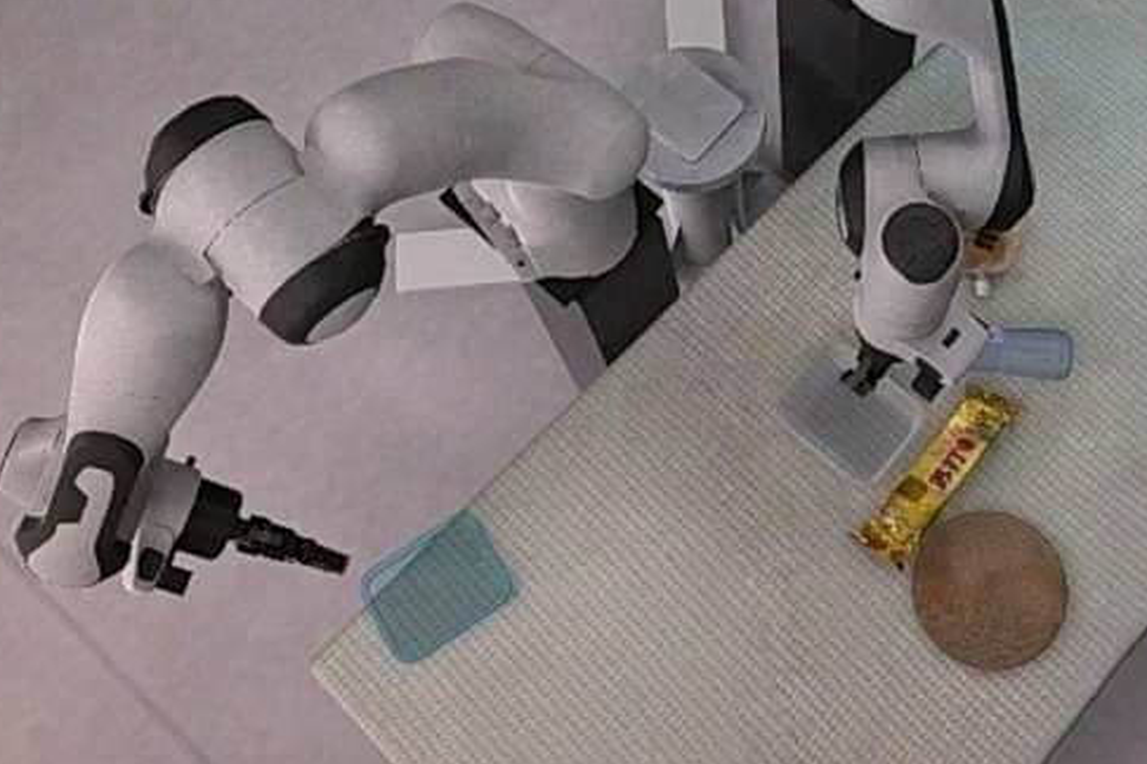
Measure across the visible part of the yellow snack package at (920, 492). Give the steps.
Actual size ≈ 21.7 cm
Opposite edges: (875, 553), (995, 394)
Size in pixels = √((995 - 875)² + (553 - 394)²) = 199 px
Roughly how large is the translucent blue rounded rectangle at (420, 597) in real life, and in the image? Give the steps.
Actual size ≈ 14.3 cm
Opposite edges: (377, 626), (495, 550)
Size in pixels = √((495 - 377)² + (626 - 550)²) = 140 px
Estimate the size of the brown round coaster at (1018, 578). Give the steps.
Actual size ≈ 16.3 cm
Opposite edges: (990, 512), (990, 672)
Size in pixels = 672 - 512 = 160 px
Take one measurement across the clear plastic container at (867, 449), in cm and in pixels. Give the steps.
Actual size ≈ 14.5 cm
Opposite edges: (798, 372), (903, 456)
Size in pixels = √((903 - 798)² + (456 - 372)²) = 134 px
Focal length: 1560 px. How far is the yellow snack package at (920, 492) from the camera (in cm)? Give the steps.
Depth = focal length × actual size / size in pixels = 1560 × 21.7 / 199 = 170.1 cm
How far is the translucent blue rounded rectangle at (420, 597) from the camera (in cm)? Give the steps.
Depth = focal length × actual size / size in pixels = 1560 × 14.3 / 140 = 159.3 cm
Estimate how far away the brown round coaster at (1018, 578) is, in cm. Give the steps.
Depth = focal length × actual size / size in pixels = 1560 × 16.3 / 160 = 158.9 cm
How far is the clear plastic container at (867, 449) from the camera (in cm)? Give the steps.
Depth = focal length × actual size / size in pixels = 1560 × 14.5 / 134 = 168.8 cm
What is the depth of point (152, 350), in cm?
121.4
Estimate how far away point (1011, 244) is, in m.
1.792
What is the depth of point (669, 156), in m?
2.091
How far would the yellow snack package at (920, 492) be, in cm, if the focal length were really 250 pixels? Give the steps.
Depth = focal length × actual size / size in pixels = 250 × 21.7 / 199 = 27.3 cm
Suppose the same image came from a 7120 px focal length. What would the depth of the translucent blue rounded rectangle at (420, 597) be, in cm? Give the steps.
Depth = focal length × actual size / size in pixels = 7120 × 14.3 / 140 = 727.3 cm
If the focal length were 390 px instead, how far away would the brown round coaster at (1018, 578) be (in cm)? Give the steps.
Depth = focal length × actual size / size in pixels = 390 × 16.3 / 160 = 39.7 cm
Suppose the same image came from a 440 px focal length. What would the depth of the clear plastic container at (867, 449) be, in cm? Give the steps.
Depth = focal length × actual size / size in pixels = 440 × 14.5 / 134 = 47.6 cm
